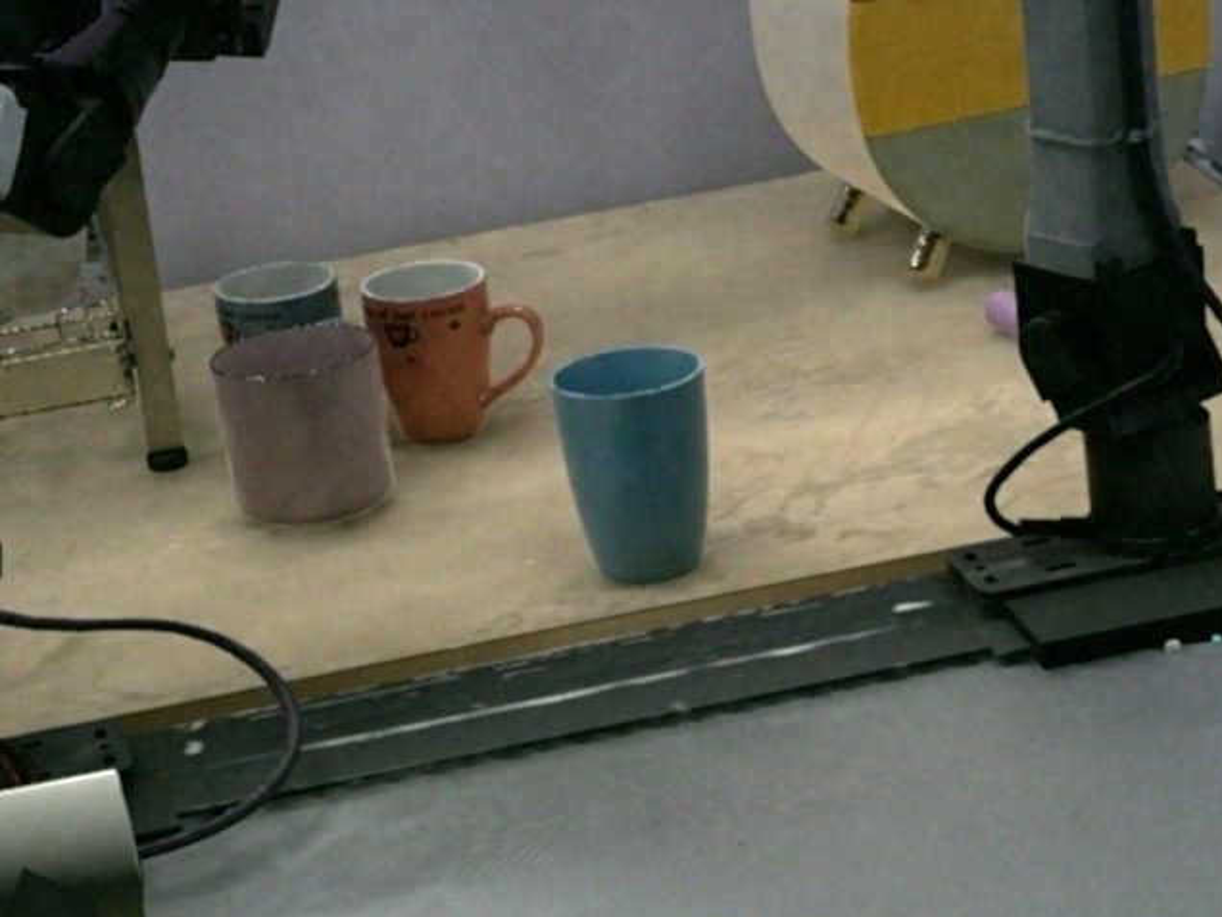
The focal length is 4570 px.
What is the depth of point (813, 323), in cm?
266.2
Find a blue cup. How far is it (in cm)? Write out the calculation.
Position in the image: (659, 525)
Opposite edges: (621, 348), (664, 582)
Size in the image = sqrt((664 - 621)^2 + (582 - 348)^2) = 238 px
Actual size: about 12.3 cm
Depth = focal length * actual size / size in the image = 4570 * 12.3 / 238 = 236.2 cm
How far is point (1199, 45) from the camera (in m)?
2.707
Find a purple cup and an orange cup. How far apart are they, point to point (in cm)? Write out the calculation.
Purple cup: pixel (335, 408), depth: about 240.6 cm
Orange cup: pixel (425, 339), depth: about 249.9 cm
Gap across the image: about 6.1 cm
Depth gap = 249.9 - 240.6 = 9.3 cm
Distance = sqrt(gap across the image^2 + depth gap^2) = sqrt(6.1^2 + 9.3^2) = 11.1 cm
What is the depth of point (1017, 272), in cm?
219.7
